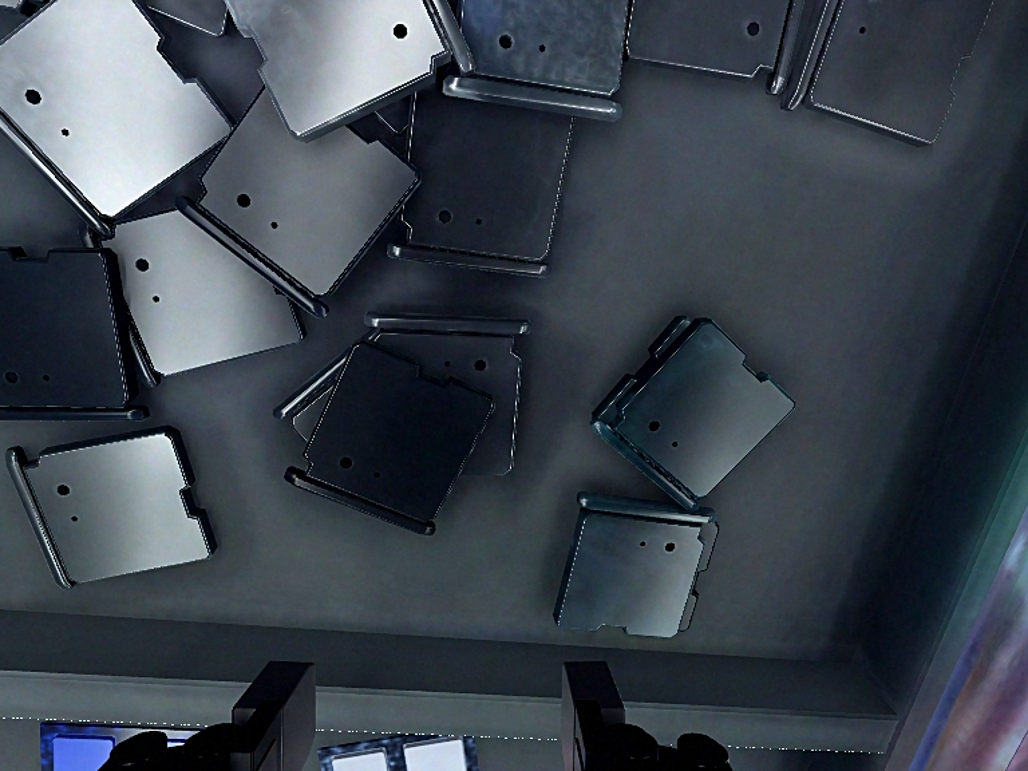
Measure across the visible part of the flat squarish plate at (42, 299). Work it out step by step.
Real size ≈ 3.9 cm
Opposite edges: (28, 255), (61, 421)
Apparent size = √((61 − 28)² + (421 − 255)²) = 169 px
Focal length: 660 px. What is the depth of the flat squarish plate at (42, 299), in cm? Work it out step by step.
Depth = focal length × real size / apparent size = 660 × 3.9 / 169 = 15.2 cm
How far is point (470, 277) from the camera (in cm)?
16.6
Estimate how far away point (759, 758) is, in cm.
22.3
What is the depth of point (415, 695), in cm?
17.2
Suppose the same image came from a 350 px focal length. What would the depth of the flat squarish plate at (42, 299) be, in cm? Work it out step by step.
Depth = focal length × real size / apparent size = 350 × 3.9 / 169 = 8.1 cm
